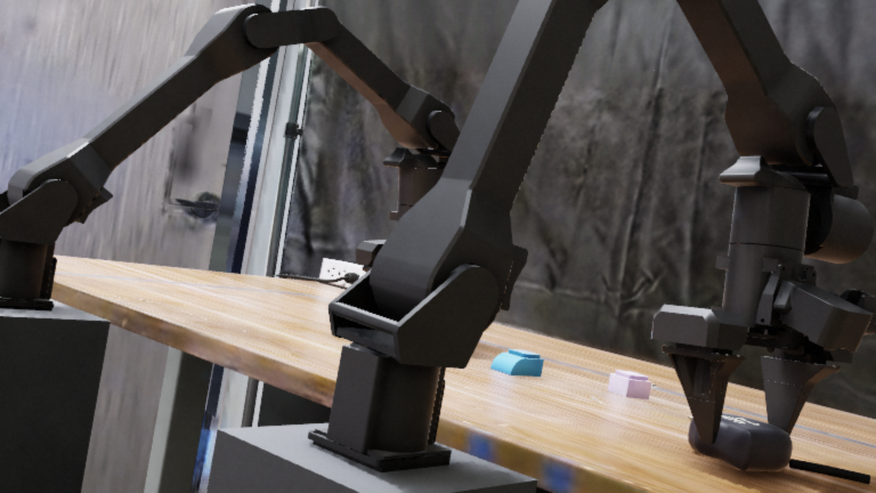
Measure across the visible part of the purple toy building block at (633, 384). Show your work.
Real size ≈ 4.5 cm
Edges: (609, 380), (651, 388)
Apparent size = sqrt((651 - 609)^2 + (388 - 380)^2) = 43 px
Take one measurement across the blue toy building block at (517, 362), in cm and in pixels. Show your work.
Real size ≈ 5.5 cm
Edges: (492, 360), (542, 364)
Apparent size = sqrt((542 - 492)^2 + (364 - 360)^2) = 50 px
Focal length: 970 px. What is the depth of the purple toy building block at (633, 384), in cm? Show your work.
Distance = focal length * real size / apparent size = 970 * 4.5 / 43 = 101.5 cm
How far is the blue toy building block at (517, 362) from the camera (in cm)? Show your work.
Distance = focal length * real size / apparent size = 970 * 5.5 / 50 = 106.7 cm
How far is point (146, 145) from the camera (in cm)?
287.9
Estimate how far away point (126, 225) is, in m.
2.867
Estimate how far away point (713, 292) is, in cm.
139.1
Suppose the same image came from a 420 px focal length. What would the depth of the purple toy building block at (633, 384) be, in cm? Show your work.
Distance = focal length * real size / apparent size = 420 * 4.5 / 43 = 44.0 cm
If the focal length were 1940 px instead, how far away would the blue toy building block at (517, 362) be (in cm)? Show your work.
Distance = focal length * real size / apparent size = 1940 * 5.5 / 50 = 213.4 cm
